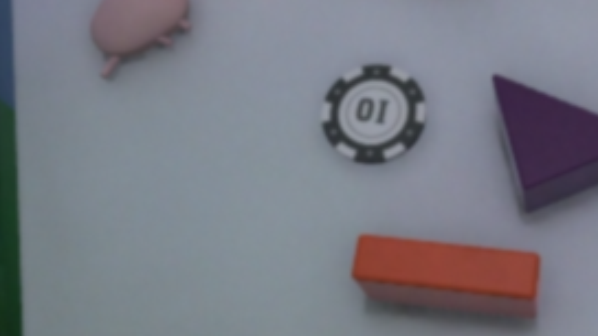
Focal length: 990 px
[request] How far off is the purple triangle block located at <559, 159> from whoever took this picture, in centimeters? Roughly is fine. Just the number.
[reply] 32
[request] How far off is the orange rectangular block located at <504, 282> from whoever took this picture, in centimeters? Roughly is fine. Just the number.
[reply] 30
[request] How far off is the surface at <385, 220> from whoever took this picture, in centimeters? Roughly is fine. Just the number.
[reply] 35
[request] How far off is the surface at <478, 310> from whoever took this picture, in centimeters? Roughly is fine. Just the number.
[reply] 33
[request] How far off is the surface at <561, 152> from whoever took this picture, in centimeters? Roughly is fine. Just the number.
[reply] 32
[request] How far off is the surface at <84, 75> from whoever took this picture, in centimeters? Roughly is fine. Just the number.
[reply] 41
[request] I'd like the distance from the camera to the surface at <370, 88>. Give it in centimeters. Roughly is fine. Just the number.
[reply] 37
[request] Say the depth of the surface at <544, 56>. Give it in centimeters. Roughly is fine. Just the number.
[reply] 36
